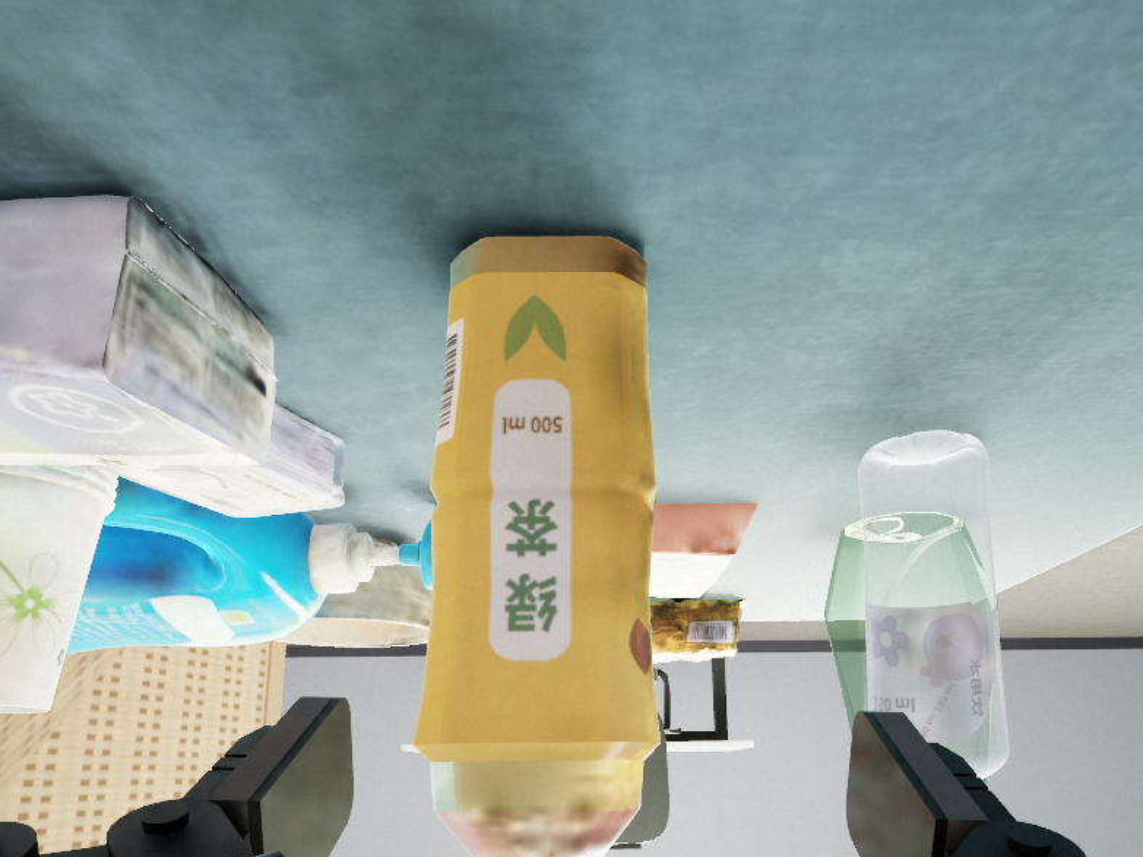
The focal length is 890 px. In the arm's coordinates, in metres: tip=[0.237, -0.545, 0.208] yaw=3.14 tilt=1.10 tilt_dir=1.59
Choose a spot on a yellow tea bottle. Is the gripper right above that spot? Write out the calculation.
Yellow tea bottle: pixel (560, 574)
Where the gripper would land: (594, 57)
Gap right in the image ≈ -0.010 m
Gap up in the image ≈ -0.058 m
Image right, in the arm's axes = (cos(yaw), sin(yaw)) = (cos(3.14), sin(3.14)) = (-1.000, 0.002)
Image up, in the arm's axes = (-sin(yaw), cos(yaw)) = (-0.002, -1.000)
Move = gap right * image right + gap up * image up = -0.010 * (-1.000, 0.002) + (-0.058) * (-0.002, -1.000) = (0.010, 0.058) m
Target = tip + move = (0.237, -0.545) + (0.010, 0.058) = (0.247, -0.487) m
Length of the move = sqrt(0.010^2 + 0.058^2) = 0.059 m
Lined up (within 0.02 m)? 0.059 >= 0.02, so no
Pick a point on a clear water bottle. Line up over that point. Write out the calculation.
Clear water bottle: pixel (939, 500)
Where the gripper would land: (594, 57)
Gap right in the image ≈ 0.143 m
Gap up in the image ≈ -0.205 m
Image right, in the arm's axes = (cos(yaw), sin(yaw)) = (cos(3.14), sin(3.14)) = (-1.000, 0.002)
Image up, in the arm's axes = (-sin(yaw), cos(yaw)) = (-0.002, -1.000)
Move = gap right * image right + gap up * image up = 0.143 * (-1.000, 0.002) + (-0.205) * (-0.002, -1.000) = (-0.143, 0.205) m
Target = tip + move = (0.237, -0.545) + (-0.143, 0.205) = (0.094, -0.340) m
Length of the move = sqrt((-0.143)^2 + 0.205^2) = 0.250 m
Lined up already (within 0.02 m)? 0.250 >= 0.02, so no
